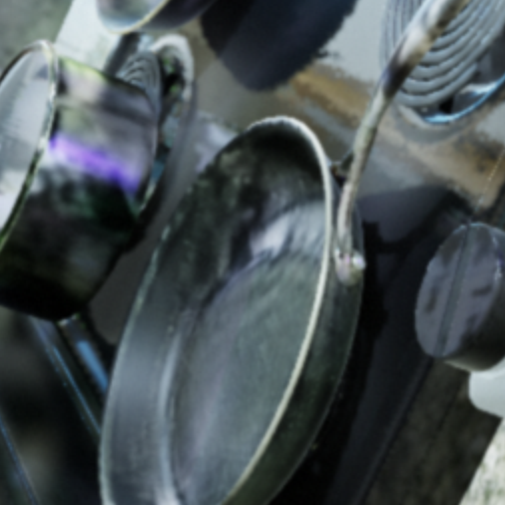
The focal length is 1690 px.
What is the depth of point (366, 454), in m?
0.92
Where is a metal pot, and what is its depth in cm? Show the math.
Location: (58, 212)
Endpoints: (18, 311), (109, 74)
Apparent span = sqrt((109 - 18)^2 + (311 - 74)^2) = 254 px
Physical span: about 19.9 cm
Distance = focal length * physical span / apparent span = 1690 * 19.9 / 254 = 132.4 cm
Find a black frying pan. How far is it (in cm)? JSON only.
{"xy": [264, 390], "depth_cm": 101.7}
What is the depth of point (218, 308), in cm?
111.3
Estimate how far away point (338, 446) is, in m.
0.96
